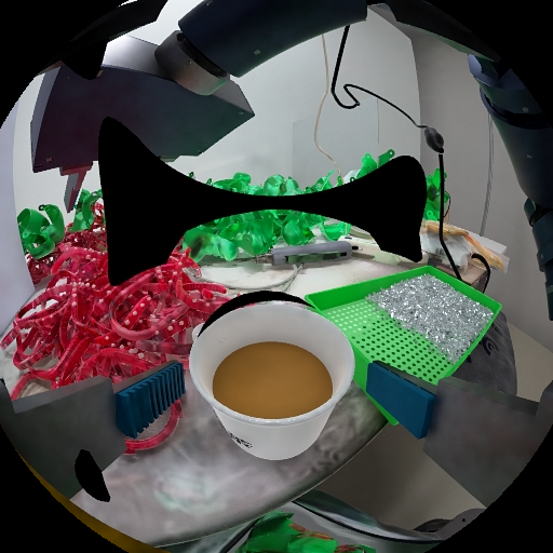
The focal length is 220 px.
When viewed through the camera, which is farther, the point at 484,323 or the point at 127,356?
the point at 484,323

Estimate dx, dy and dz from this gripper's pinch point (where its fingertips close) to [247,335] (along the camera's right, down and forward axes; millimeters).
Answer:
(-17, -14, 35)

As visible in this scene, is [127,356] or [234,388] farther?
[127,356]

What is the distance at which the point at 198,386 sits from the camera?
0.232 feet

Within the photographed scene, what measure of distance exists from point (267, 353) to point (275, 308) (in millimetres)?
28

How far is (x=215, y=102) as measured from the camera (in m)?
0.11

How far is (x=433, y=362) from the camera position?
14.8 centimetres

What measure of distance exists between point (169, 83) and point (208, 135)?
0.285ft

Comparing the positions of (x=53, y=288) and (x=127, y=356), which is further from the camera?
(x=53, y=288)

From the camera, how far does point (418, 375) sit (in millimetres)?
139

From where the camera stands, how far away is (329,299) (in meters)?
0.23

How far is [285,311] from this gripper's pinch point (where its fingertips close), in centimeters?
4.3

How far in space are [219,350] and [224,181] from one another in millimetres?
445

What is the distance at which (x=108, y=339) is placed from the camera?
0.14 metres

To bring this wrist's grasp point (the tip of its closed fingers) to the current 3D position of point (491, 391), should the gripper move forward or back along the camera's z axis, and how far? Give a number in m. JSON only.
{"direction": "back", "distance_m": 0.065}

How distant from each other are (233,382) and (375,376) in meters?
0.07

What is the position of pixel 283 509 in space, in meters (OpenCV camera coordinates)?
(0.015, 0.508, 0.273)

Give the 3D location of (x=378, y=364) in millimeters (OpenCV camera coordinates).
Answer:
(48, 41, 87)

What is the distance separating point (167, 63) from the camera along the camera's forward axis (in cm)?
6.1

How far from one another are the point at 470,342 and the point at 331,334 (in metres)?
0.18

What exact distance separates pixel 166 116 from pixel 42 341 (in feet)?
0.86

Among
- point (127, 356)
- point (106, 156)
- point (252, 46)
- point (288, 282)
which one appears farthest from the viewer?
point (288, 282)

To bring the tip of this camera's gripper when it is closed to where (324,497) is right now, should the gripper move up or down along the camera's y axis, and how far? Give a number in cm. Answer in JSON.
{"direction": "down", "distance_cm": 18.4}

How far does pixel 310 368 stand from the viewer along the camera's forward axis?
11.0 cm

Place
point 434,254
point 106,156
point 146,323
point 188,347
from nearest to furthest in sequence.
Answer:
point 106,156
point 188,347
point 146,323
point 434,254

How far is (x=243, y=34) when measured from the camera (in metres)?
0.05

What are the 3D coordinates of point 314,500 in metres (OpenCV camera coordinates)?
(0.038, 0.222, 0.129)
